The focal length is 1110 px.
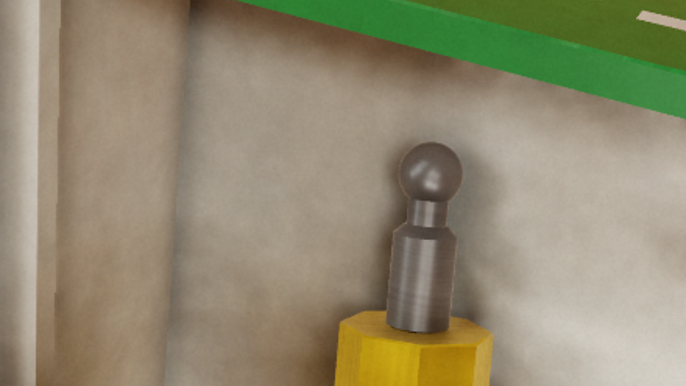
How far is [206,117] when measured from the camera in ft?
0.560

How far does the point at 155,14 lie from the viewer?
15.7 cm

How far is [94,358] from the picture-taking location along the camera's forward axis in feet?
0.556

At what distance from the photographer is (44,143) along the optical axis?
13.1 centimetres

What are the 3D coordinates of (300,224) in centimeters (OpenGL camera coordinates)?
(-0.6, -0.5, -17.1)

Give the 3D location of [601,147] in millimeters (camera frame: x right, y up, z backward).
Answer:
(34, 6, -146)

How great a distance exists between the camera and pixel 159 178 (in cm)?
17.2

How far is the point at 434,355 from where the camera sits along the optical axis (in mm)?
146

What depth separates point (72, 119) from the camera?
0.479 feet

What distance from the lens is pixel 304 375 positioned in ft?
0.594

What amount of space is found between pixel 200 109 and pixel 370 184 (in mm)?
29

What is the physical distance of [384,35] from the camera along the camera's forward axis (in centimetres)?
10.2

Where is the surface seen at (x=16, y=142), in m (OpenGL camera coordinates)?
(-0.038, 0.006, -0.132)
